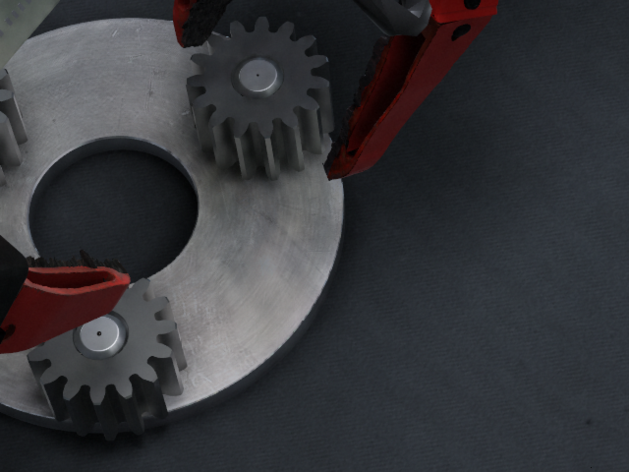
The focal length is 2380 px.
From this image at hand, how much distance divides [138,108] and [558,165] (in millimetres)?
128

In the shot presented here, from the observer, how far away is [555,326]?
27.04 inches

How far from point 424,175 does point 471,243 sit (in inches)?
1.07

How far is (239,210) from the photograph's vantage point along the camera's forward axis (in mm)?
703

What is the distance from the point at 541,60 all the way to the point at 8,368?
18.8 cm

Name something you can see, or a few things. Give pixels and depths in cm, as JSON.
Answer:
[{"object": "silver planetary gear", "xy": [306, 97], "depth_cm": 69.1}]

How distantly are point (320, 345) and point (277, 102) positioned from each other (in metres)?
0.072

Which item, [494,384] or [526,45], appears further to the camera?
[526,45]

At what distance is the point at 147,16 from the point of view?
0.749 metres

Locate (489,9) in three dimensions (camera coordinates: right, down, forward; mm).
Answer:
(46, -59, 619)

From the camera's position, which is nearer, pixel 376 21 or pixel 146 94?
pixel 376 21

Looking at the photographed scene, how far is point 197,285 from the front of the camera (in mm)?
692

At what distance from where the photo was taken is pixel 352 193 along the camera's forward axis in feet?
2.339

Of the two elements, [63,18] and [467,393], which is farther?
[63,18]

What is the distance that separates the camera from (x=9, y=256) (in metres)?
0.545

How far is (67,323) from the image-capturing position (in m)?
0.599

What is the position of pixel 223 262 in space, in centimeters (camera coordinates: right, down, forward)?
(-2.7, 0.8, 69.6)

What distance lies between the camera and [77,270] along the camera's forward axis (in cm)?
60.4
